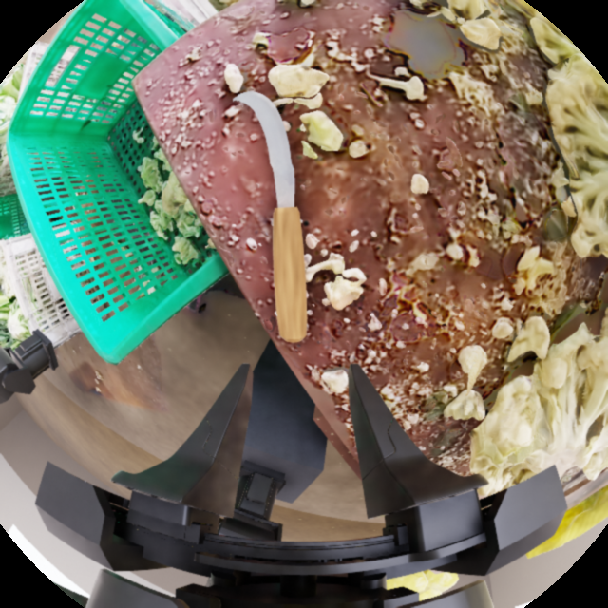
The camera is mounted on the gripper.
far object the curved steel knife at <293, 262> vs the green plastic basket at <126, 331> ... green plastic basket
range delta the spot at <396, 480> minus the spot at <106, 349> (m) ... -0.231
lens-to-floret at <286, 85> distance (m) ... 0.117
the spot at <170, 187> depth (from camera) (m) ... 0.392
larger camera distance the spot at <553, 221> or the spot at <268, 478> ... spot at <268, 478>
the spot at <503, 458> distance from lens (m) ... 0.134
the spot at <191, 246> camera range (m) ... 0.491
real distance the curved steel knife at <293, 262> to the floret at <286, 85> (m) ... 0.116
